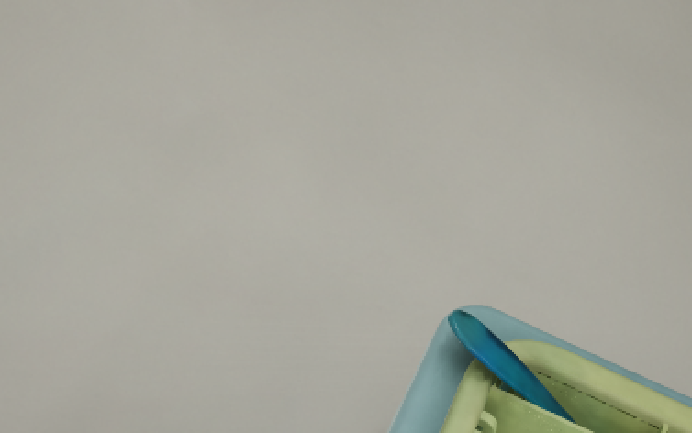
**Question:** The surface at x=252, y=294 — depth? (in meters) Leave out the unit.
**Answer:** 0.529

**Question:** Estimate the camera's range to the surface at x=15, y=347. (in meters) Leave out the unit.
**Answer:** 0.486

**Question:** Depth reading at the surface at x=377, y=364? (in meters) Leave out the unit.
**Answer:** 0.517

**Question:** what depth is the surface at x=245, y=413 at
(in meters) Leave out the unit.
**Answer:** 0.487

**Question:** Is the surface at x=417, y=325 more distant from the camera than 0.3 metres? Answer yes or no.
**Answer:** yes

